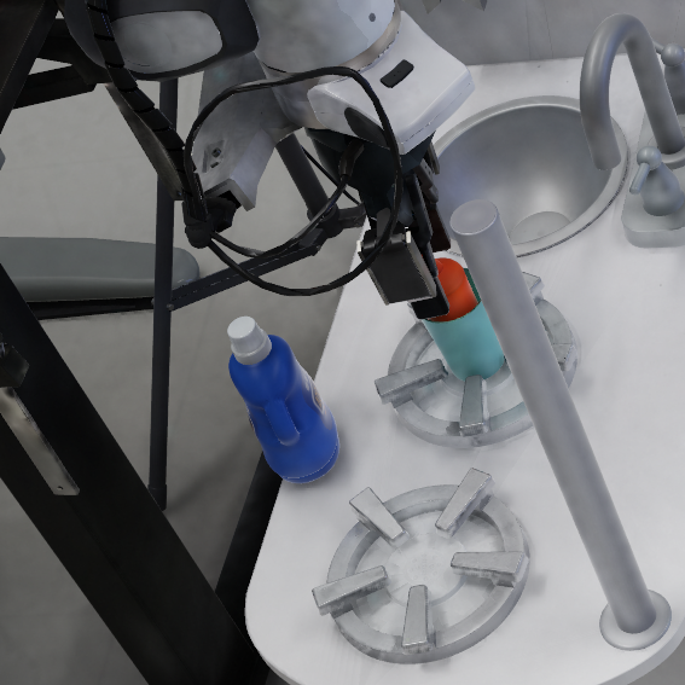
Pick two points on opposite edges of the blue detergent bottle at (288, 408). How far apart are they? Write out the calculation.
Actual size ~ 5.0 cm
Opposite edges: (251, 425), (319, 394)
Size in the image = sqrt((319 - 251)**2 + (425 - 394)**2) = 75 px
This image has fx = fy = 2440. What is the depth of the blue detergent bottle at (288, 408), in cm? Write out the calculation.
Depth = focal length * actual size / size in the image = 2440 * 5.0 / 75 = 162.7 cm
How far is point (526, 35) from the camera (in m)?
1.835
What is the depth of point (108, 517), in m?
1.864
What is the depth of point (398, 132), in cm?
138.3
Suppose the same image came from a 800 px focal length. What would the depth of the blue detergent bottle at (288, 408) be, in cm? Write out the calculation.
Depth = focal length * actual size / size in the image = 800 * 5.0 / 75 = 53.3 cm
